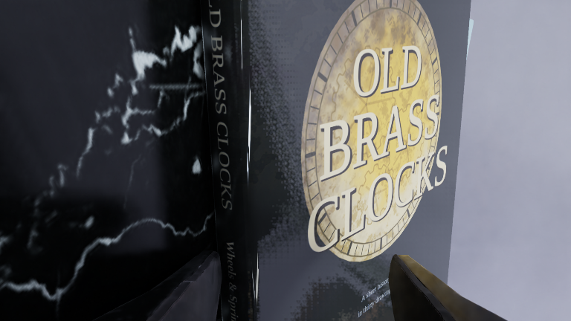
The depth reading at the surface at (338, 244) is 0.17 m.
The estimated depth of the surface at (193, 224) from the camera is 0.14 m.
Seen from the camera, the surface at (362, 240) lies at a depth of 0.18 m.
